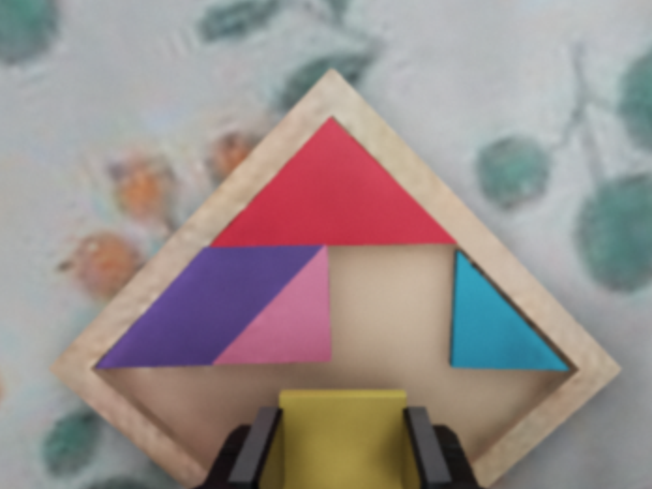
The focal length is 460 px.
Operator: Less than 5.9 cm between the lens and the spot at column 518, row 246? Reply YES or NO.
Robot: NO
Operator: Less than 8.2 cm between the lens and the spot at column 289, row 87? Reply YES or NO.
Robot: NO
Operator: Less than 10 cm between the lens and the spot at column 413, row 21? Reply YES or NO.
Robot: NO
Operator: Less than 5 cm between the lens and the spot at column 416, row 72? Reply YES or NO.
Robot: NO
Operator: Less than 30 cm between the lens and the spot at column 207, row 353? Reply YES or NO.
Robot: YES
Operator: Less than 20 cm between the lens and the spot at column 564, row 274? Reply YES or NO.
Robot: YES
